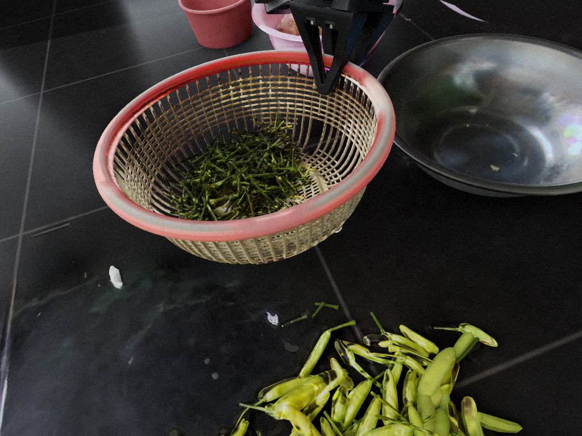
Of point (372, 308) and point (537, 182), the shallower in depth is point (372, 308).
The basket at (256, 229) sits 8.6 in from the camera.
From the lens, point (192, 184) is about 14.2 in away.
Of point (198, 27) and point (486, 189), the more distant from the viewpoint is point (198, 27).
The 3D distance between point (423, 410) and the basket at (256, 229) comes to 7.5 in.
Straight-line distance, point (486, 189) to point (192, 184): 10.9 in.
The range from the camera to point (423, 410) is 10.8 in.
